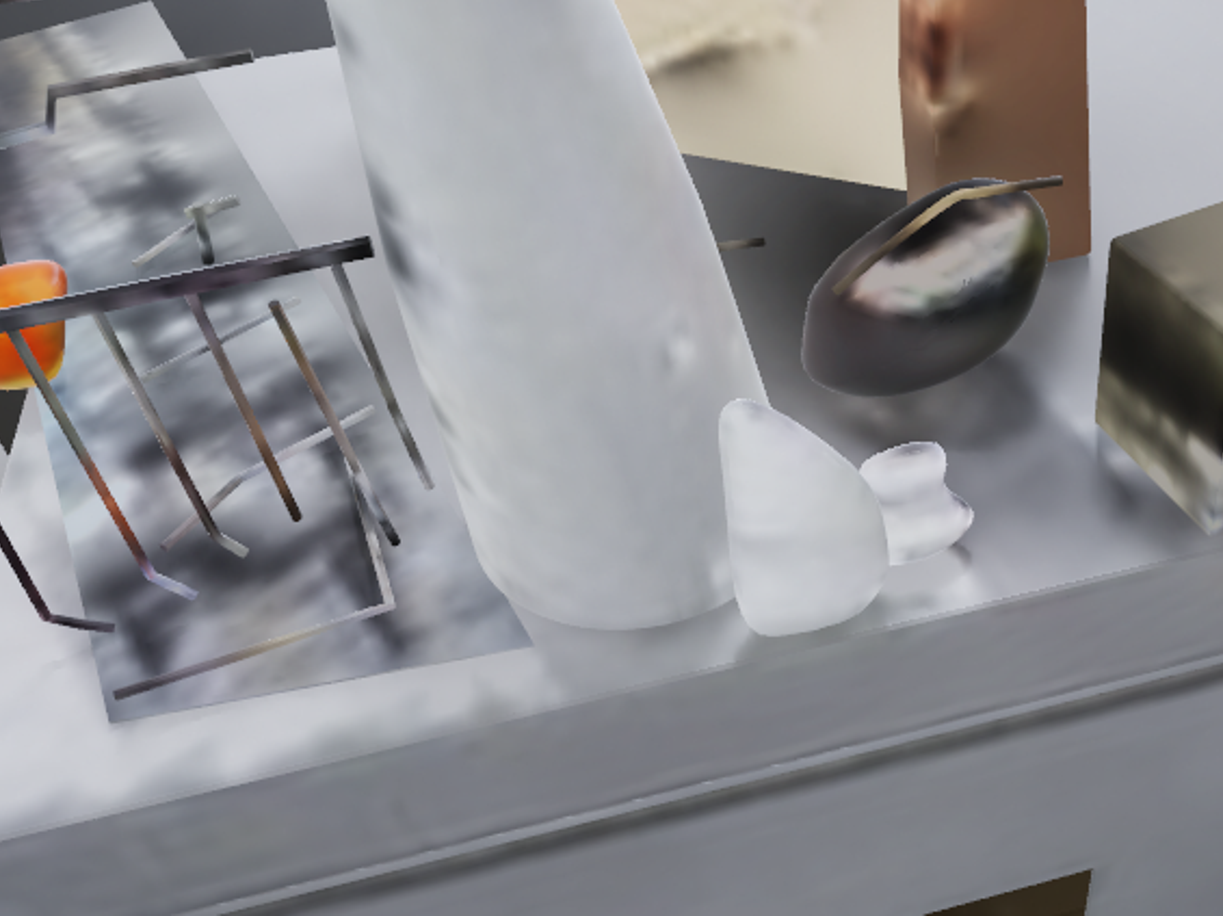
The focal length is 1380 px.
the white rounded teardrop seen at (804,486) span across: 1.6 in.
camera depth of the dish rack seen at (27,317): 13.1 in.
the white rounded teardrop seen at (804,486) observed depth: 13.7 in.
